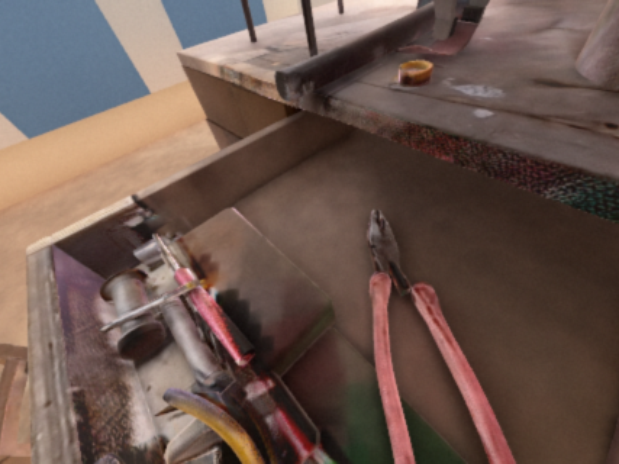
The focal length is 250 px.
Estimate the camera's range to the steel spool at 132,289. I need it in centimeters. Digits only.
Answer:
22.7
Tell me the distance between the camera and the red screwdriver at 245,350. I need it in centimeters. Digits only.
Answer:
15.8
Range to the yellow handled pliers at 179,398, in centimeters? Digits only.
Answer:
12.8
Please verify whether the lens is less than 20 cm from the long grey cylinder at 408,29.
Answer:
nope
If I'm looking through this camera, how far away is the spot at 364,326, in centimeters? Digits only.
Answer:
19.5
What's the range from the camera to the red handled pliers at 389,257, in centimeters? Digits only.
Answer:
21.7
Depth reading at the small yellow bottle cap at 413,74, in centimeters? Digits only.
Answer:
23.1
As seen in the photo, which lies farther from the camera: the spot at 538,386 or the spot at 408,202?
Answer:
spot at 408,202
